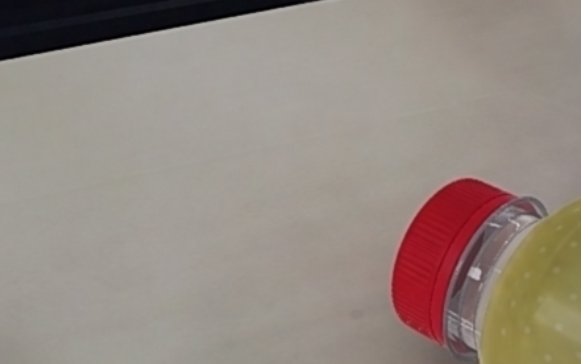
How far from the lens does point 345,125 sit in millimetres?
423

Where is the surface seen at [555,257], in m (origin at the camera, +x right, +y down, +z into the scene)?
(0.053, 0.015, 0.251)

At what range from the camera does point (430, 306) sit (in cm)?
28.1

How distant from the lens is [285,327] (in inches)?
12.99

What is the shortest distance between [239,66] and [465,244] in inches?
7.98

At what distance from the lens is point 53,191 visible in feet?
1.28

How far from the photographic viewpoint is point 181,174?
39.7 centimetres

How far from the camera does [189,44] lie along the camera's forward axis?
47.9cm

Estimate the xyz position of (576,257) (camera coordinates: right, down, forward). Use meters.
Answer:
(0.057, 0.015, 0.249)

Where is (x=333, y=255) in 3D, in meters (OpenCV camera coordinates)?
(0.012, 0.021, 0.358)

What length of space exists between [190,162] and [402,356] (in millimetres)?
115

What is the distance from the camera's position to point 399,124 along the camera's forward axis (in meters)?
0.42

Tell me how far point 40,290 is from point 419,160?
0.13 meters

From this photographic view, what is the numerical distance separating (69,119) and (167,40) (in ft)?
0.22

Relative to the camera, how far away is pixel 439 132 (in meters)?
0.42

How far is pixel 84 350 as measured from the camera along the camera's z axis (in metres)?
0.33
